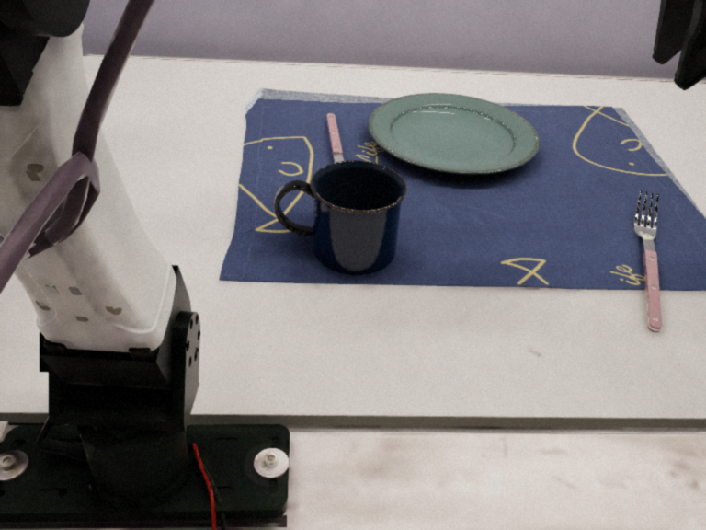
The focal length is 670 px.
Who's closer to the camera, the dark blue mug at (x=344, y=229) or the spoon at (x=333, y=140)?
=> I'd say the dark blue mug.
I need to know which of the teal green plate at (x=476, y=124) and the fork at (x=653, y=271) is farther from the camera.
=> The teal green plate, it's more distant.
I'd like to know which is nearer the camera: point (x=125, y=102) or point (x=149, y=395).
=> Point (x=149, y=395) is in front.
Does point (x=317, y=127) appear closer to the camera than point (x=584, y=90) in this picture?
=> Yes.
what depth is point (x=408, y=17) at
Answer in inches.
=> Around 42.4 inches.
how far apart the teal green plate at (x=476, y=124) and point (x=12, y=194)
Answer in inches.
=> My estimate is 29.7 inches.
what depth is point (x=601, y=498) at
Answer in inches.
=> That's 18.9 inches.
